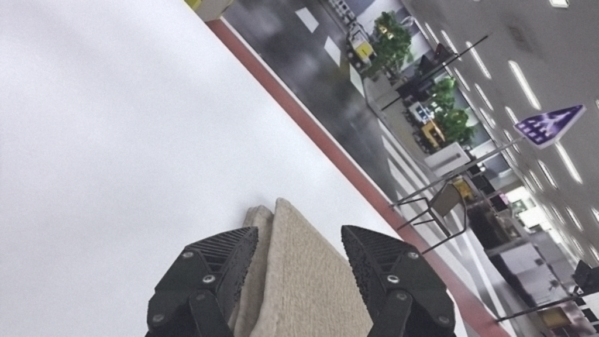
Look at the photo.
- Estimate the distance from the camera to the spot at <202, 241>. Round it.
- 6 in.
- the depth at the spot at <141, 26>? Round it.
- 14 in.
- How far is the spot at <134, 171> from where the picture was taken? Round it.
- 9 in.
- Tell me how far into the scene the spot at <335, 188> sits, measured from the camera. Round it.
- 21 in.
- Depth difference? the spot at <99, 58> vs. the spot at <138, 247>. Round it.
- 3 in.
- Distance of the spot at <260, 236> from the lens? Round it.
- 11 in.
